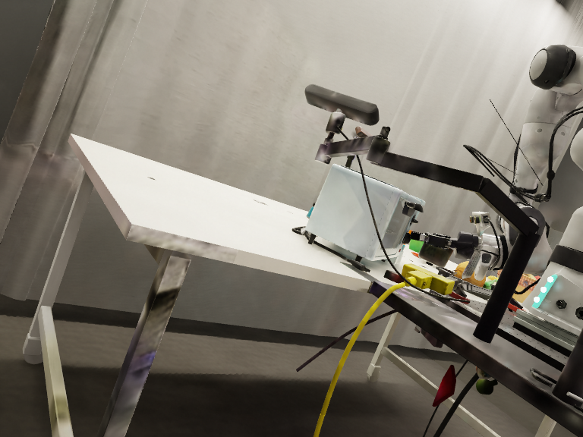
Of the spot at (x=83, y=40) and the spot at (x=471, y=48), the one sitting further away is the spot at (x=471, y=48).
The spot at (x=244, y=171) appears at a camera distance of 2.07 m.
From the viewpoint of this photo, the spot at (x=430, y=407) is 2.45 m away.
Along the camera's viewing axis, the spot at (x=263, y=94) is 2.01 m out.
